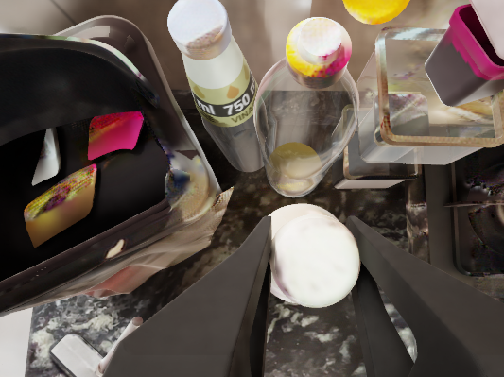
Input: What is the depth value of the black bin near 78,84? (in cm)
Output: About 19.1 cm.
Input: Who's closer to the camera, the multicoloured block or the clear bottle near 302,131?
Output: The clear bottle.
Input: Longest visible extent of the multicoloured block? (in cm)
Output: About 6.7 cm.
